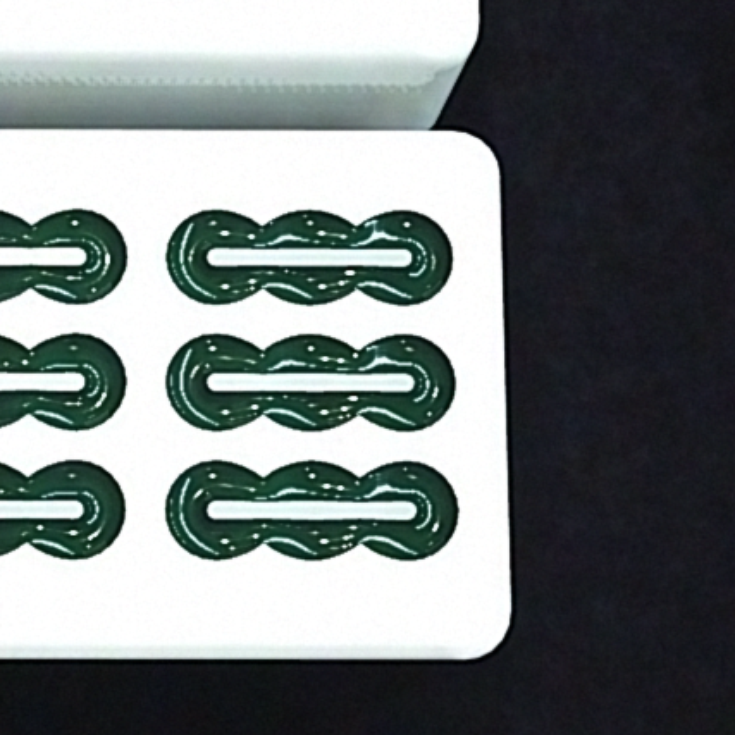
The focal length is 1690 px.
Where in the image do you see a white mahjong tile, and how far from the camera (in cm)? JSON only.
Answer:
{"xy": [128, 469], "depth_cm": 10.1}

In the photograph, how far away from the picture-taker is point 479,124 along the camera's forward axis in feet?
0.428

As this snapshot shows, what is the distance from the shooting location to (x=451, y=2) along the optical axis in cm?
10.8

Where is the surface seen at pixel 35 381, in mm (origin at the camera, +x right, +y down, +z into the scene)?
(-20, 1, 101)

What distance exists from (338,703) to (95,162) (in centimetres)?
4.4

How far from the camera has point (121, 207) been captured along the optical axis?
0.104m

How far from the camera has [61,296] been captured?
103 millimetres

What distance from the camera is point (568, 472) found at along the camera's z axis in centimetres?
12.7

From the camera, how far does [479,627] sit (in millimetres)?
102

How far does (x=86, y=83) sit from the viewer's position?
11.1cm

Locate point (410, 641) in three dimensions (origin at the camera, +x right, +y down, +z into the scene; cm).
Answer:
(0.3, 1.6, 10.2)

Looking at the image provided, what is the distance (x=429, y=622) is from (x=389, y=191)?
0.026 m

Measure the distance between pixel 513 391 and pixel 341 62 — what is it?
3.1 cm

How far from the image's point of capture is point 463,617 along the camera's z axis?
0.334 ft

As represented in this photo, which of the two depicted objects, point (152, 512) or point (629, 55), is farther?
point (629, 55)

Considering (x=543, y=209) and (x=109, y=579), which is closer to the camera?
(x=109, y=579)
